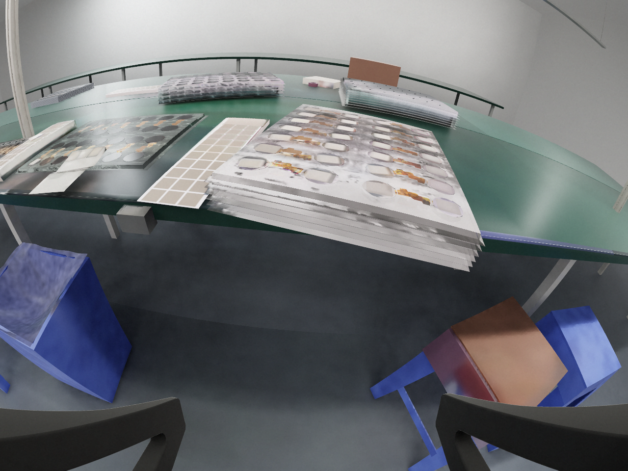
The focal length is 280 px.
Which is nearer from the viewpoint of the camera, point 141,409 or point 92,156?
point 141,409

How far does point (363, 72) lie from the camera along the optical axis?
3.774 feet

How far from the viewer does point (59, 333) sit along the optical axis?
0.442 metres

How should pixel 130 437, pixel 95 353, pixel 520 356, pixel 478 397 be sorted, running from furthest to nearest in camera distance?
pixel 95 353, pixel 520 356, pixel 478 397, pixel 130 437

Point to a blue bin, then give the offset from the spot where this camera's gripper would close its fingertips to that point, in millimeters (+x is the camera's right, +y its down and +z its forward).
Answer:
(45,300), offset (-779, 128, 447)

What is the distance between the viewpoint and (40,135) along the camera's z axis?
1.534 feet

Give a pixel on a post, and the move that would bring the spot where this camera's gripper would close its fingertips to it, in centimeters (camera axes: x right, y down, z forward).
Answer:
(27, 125), offset (-90.3, -40.7, 41.0)

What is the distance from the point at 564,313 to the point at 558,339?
0.105 meters

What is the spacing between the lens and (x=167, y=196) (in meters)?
0.320

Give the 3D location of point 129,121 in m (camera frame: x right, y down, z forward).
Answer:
(-0.491, -0.303, 0.584)

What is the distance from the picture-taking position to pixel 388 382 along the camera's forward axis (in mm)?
759

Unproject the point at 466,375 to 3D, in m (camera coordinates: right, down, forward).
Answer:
(0.332, 0.304, 0.489)

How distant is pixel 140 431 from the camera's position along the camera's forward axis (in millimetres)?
51

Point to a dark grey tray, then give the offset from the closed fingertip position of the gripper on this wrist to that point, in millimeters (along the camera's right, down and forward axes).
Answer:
[187,124], offset (-293, -319, 488)

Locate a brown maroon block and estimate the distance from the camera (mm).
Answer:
(482, 369), 465 mm

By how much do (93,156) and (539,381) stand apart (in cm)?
101.3

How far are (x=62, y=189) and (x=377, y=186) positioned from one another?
452 millimetres

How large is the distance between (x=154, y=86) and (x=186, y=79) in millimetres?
274

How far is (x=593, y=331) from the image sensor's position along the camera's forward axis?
1.751 ft

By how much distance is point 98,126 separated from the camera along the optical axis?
0.561 metres

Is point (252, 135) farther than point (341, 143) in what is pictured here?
Yes

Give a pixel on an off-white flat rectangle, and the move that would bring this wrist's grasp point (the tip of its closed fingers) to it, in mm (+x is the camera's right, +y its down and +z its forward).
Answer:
(71, 169), offset (-404, -172, 254)
